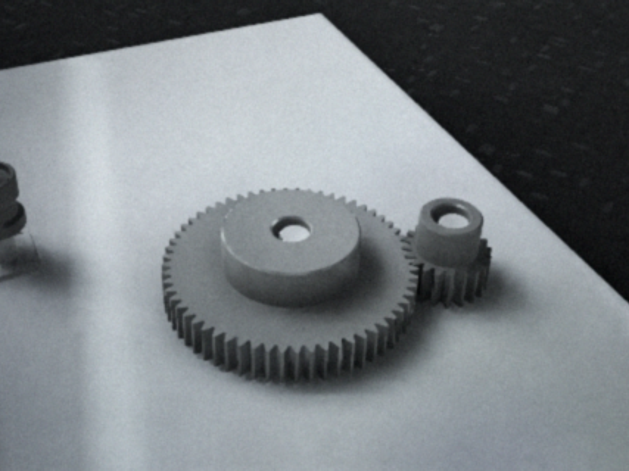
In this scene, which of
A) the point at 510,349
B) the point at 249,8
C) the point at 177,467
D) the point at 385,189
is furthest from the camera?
the point at 249,8

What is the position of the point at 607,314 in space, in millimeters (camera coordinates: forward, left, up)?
(245, -73, -20)

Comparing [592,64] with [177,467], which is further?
[592,64]

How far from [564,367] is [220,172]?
115mm

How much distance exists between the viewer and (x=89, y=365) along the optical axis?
22.5cm

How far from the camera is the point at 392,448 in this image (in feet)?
0.686

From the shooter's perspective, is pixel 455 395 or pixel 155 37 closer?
pixel 455 395

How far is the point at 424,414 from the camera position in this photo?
21.7 centimetres

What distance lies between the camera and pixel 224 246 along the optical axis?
0.755 feet

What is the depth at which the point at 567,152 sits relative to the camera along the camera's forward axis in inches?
12.44

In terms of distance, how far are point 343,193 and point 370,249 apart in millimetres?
39

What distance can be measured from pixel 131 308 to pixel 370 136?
0.337 feet

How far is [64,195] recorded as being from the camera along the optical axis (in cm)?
27.7

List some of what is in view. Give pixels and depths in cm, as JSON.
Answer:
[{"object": "large grey gear", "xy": [295, 290], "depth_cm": 22.5}]

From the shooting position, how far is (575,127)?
1.075ft

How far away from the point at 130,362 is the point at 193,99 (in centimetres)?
12.0

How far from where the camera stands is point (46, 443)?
20.7cm

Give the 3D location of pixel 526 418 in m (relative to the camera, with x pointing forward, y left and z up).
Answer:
(0.217, -0.047, -0.041)
